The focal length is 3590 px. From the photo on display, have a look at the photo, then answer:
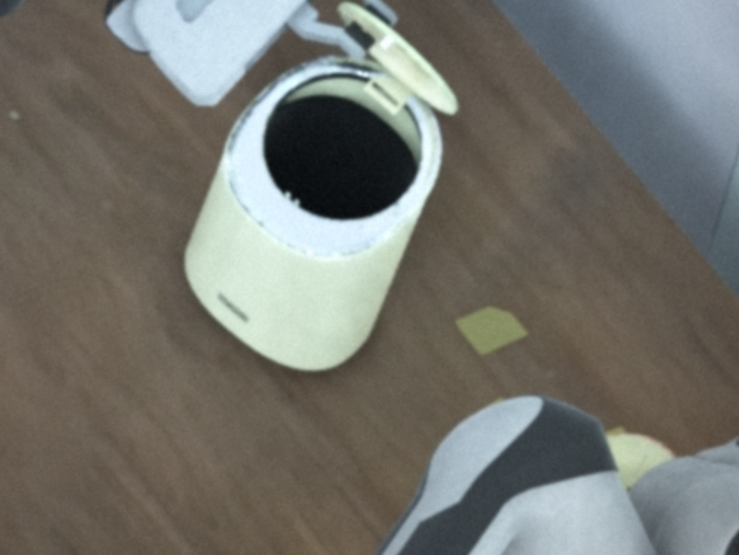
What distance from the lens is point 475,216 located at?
90.77 inches

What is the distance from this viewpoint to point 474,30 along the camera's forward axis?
2341 mm

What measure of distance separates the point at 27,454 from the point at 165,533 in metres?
0.101

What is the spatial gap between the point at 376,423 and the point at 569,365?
0.128 m

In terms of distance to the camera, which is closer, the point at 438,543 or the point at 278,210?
the point at 438,543

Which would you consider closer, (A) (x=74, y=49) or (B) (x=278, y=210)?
(B) (x=278, y=210)

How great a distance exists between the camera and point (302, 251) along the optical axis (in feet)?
6.980

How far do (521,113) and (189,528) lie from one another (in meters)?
0.346

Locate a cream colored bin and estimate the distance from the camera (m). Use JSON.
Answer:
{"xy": [335, 175], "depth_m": 2.246}

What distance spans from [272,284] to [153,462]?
16.2 cm

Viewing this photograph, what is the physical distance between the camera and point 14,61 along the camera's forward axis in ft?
7.666

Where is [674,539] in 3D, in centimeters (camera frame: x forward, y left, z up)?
(182.9, -15.5, -13.3)

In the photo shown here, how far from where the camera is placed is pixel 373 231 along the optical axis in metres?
2.134

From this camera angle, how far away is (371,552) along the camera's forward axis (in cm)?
224.4

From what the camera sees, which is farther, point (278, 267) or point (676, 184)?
point (676, 184)

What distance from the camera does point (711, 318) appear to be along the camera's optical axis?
2.286m

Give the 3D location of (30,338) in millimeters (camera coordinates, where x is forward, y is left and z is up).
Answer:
(2283, 215, -39)

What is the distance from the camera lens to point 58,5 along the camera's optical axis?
2347 mm
